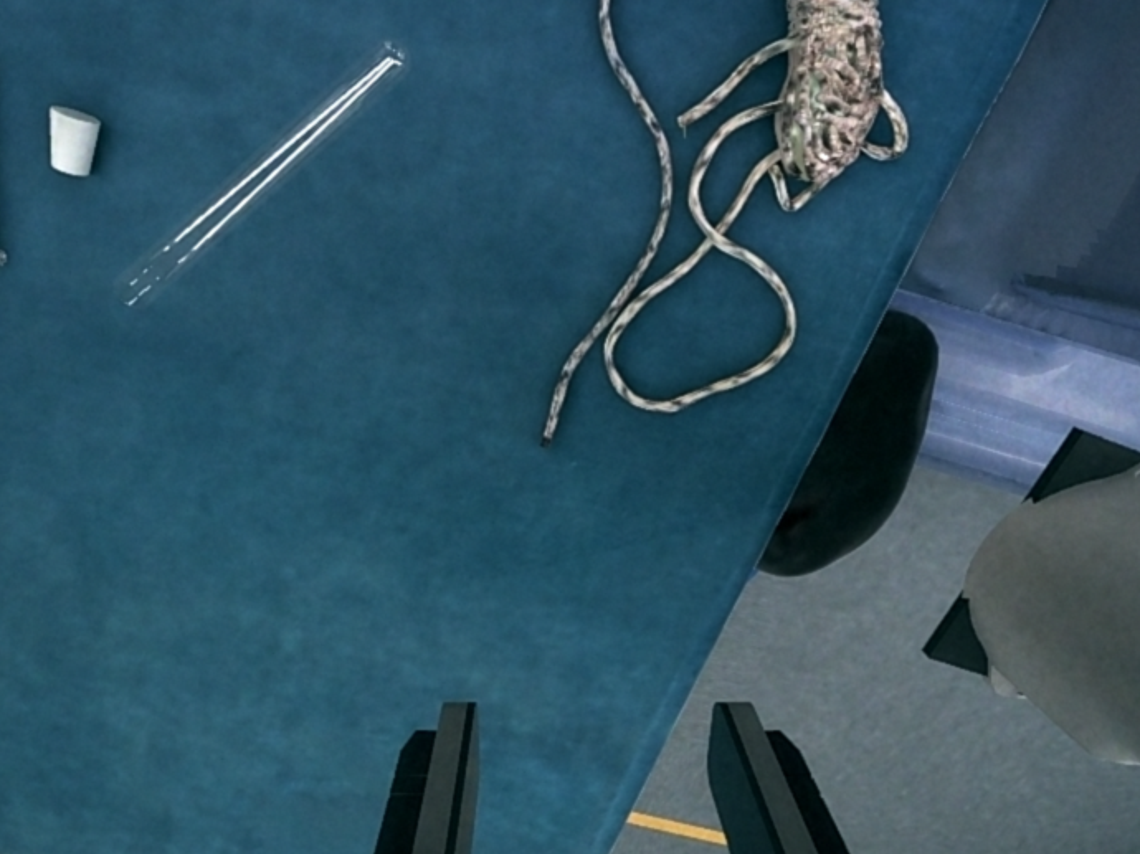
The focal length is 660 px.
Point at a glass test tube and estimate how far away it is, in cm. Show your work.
Location: (227, 199)
Opposite edges: (124, 302), (406, 45)
Size in pixels = sqrt((406 - 124)^2 + (302 - 45)^2) = 382 px
Physical size ≈ 19.2 cm
Distance from the camera = focal length * physical size / size in pixels = 660 * 19.2 / 382 = 33.2 cm
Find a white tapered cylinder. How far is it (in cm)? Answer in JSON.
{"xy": [66, 154], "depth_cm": 31.9}
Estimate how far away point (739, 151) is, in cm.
33.6
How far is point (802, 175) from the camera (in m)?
0.324
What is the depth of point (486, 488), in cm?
40.0
